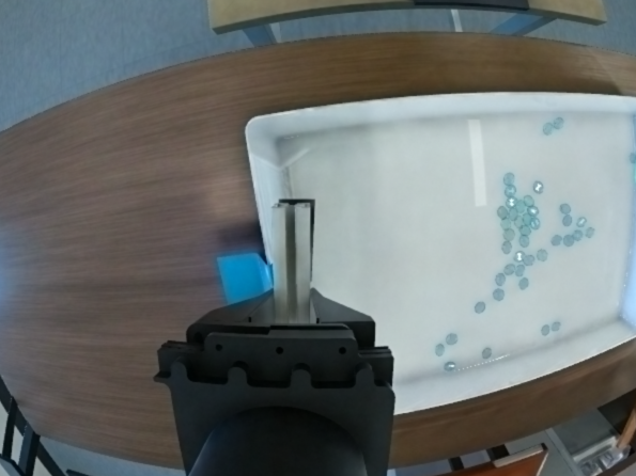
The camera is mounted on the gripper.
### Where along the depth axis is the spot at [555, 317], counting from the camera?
Roughly 10.8 in

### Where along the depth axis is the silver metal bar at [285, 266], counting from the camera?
Roughly 7.0 in

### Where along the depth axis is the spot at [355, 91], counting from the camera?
Roughly 9.1 in

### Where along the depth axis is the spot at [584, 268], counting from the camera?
Roughly 10.3 in

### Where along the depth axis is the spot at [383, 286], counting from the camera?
Roughly 10.5 in

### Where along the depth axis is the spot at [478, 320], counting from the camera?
Roughly 10.8 in

